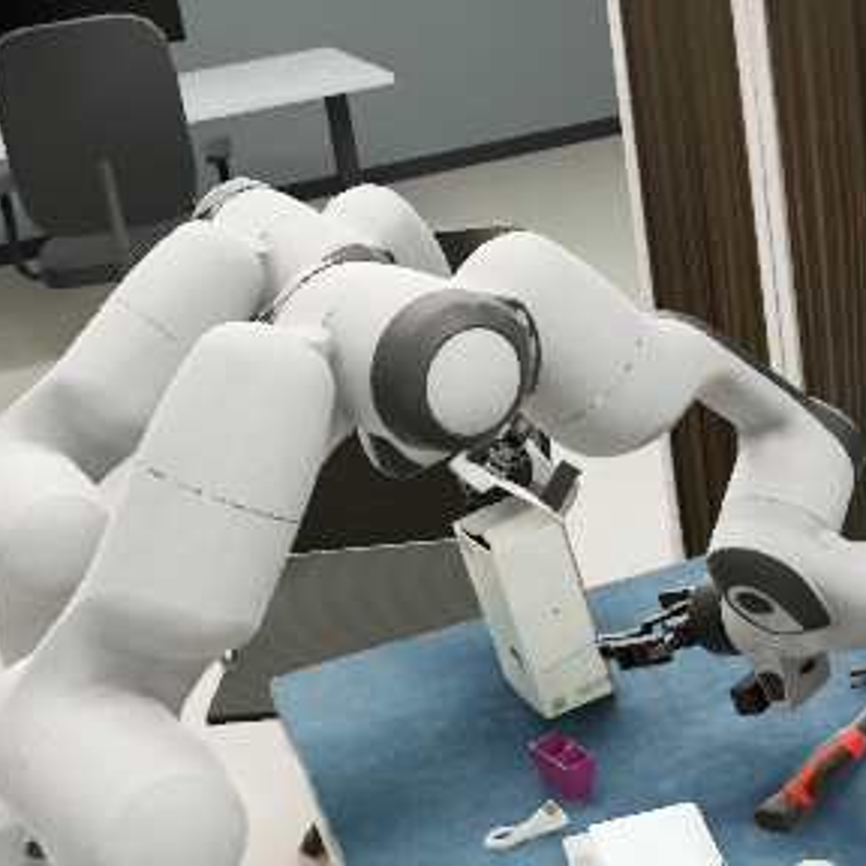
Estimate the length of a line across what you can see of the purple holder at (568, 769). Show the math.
True span ≈ 7.2 cm
Endpoints: (529, 743), (592, 785)
Span in the image = √((592 - 529)² + (785 - 743)²) = 76 px
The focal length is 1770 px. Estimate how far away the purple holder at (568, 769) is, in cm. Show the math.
Distance from the camera = focal length × true span / span in the image = 1770 × 7.2 / 76 = 167.7 cm
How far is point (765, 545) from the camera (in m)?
1.362
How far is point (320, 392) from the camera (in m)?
1.096
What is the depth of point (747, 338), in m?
2.185
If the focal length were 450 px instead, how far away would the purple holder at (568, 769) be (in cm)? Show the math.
Distance from the camera = focal length × true span / span in the image = 450 × 7.2 / 76 = 42.6 cm
